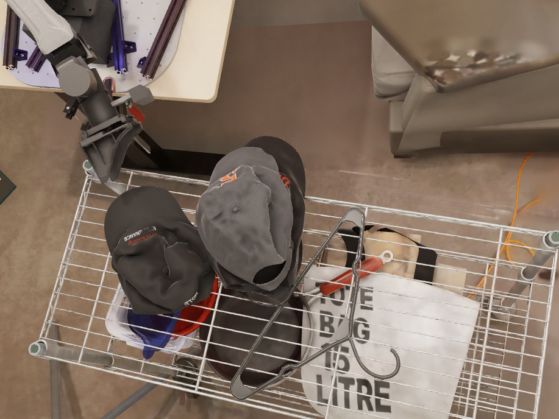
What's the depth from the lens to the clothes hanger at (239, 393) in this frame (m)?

1.25

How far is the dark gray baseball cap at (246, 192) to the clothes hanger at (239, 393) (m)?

0.36

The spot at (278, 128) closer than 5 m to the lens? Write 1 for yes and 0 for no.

1

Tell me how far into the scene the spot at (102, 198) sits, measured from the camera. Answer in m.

2.51

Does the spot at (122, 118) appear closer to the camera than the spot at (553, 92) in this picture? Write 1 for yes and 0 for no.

1

